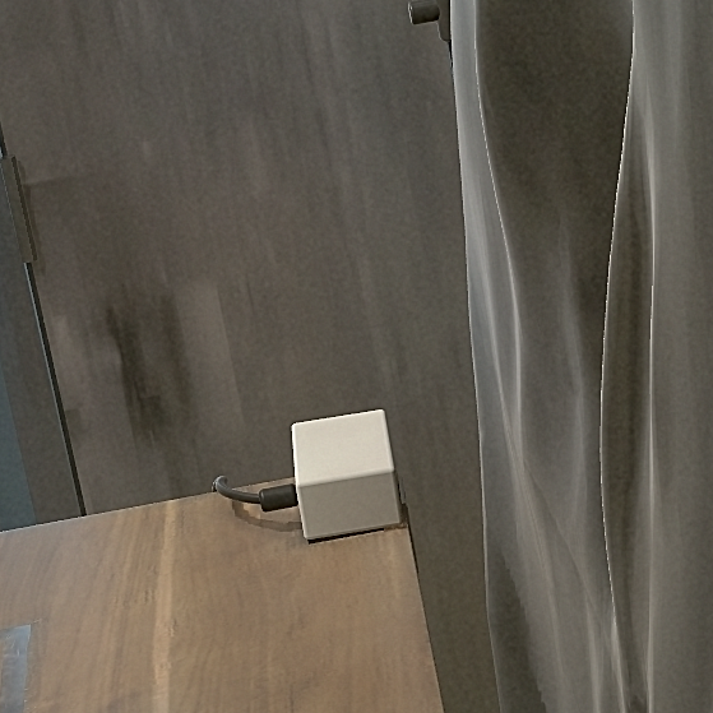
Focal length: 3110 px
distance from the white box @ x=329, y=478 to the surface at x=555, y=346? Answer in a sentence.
The surface at x=555, y=346 lies at a distance from the white box @ x=329, y=478 of about 1.0 ft.
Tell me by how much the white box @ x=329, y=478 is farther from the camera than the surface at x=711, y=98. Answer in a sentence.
Relative to the camera, the white box @ x=329, y=478 is deeper than the surface at x=711, y=98 by 2.7 ft.
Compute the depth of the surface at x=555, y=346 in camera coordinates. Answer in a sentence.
Along the camera's viewing axis, the surface at x=555, y=346 is 6.3 ft out.
